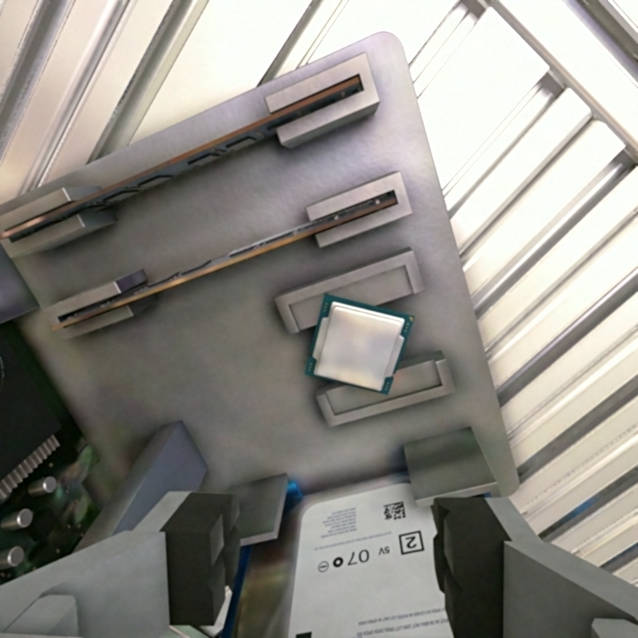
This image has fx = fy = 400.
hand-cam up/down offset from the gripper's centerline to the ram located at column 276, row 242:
Up 2.7 in.
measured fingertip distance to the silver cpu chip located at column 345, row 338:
3.3 in.
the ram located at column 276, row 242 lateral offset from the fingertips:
Left 0.9 in.
